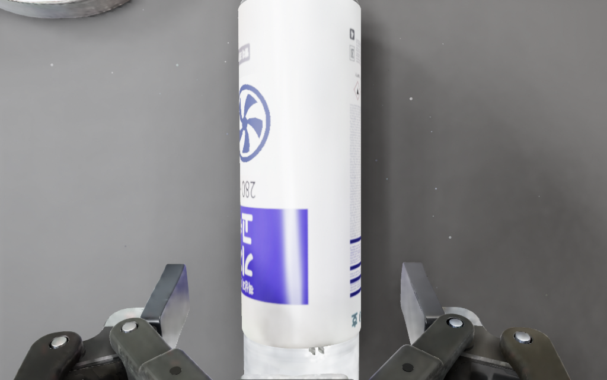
Operator: how far away is the surface at (x=382, y=271) from the camera in this shot
A rough figure will do.
Robot: 28 centimetres
Operator: how far away is the white can at (x=297, y=253) from the camera in this shot
A rough figure will do.
Robot: 22 centimetres
Operator: how far away is the surface at (x=549, y=272) from the camera in this shot
A rough figure will do.
Robot: 29 centimetres
Operator: how far away is the surface at (x=368, y=325) from the camera in this shot
A rough figure will do.
Robot: 29 centimetres
Operator: how far away is the surface at (x=138, y=89) from the camera in this shot
A rough figure will do.
Robot: 28 centimetres
Operator: how far away is the surface at (x=90, y=203) from the camera in this shot
A rough figure will do.
Robot: 28 centimetres
